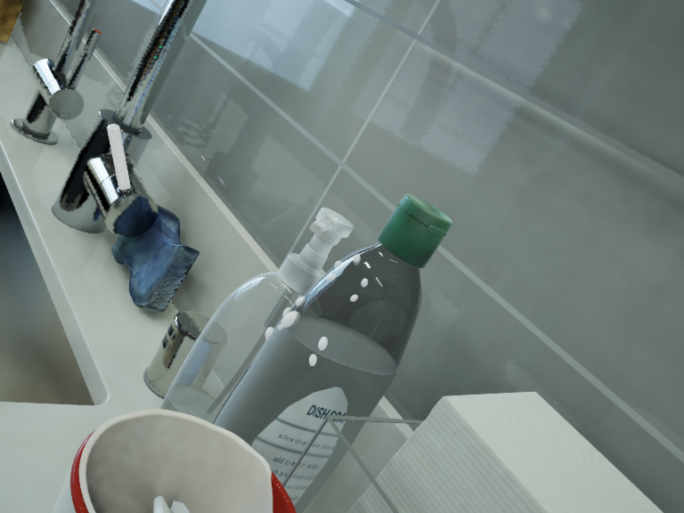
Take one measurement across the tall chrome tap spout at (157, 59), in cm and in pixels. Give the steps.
Physical size ~ 2.7 cm
Edges: (144, 52), (172, 67)
Size in pixels = sqrt((172 - 144)**2 + (67 - 52)**2) = 32 px
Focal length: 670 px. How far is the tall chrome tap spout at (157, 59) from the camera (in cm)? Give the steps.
Depth = focal length * physical size / size in pixels = 670 * 2.7 / 32 = 56.5 cm
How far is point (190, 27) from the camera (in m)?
0.607
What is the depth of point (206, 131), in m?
0.665
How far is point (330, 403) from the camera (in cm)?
37.4
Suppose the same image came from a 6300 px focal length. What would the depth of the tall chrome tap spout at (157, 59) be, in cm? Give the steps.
Depth = focal length * physical size / size in pixels = 6300 * 2.7 / 32 = 531.6 cm
